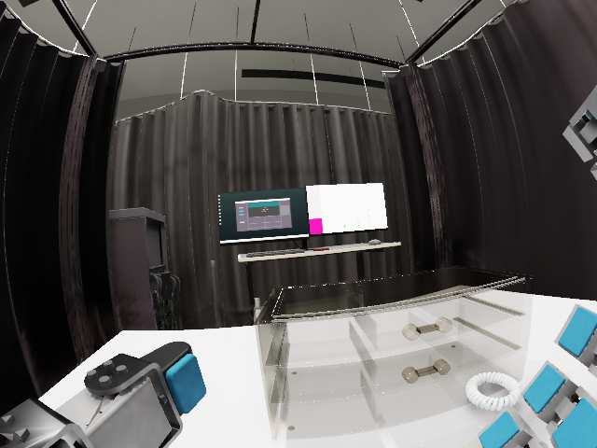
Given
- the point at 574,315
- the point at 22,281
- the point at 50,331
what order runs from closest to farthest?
the point at 574,315 < the point at 22,281 < the point at 50,331

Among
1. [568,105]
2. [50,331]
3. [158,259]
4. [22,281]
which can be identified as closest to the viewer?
[568,105]

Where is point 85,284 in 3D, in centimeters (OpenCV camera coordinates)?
(-120.6, 34.0, 114.3)

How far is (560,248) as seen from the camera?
2.798 feet

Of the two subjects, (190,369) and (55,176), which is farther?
(55,176)

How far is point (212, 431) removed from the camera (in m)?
0.167

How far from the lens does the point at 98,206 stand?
1.213 m

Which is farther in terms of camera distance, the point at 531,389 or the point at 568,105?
the point at 568,105

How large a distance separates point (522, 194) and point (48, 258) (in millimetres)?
2634

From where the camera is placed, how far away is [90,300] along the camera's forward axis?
3.760ft

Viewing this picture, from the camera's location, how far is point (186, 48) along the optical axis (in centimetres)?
119.8

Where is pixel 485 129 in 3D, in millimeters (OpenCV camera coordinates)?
(1202, -609, 1344)

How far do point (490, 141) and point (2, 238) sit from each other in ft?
8.889

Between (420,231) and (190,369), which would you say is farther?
(420,231)

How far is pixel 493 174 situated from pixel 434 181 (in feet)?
1.369

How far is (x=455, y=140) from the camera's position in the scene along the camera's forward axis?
61.51 inches

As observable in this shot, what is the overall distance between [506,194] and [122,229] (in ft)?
7.307

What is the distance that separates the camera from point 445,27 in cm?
107.9

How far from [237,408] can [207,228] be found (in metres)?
1.680

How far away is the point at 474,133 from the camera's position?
1.398m

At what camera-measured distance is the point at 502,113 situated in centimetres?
120.3

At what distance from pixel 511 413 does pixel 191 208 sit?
1945 mm

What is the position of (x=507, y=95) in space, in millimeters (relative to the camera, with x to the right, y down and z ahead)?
(1232, -755, 1097)
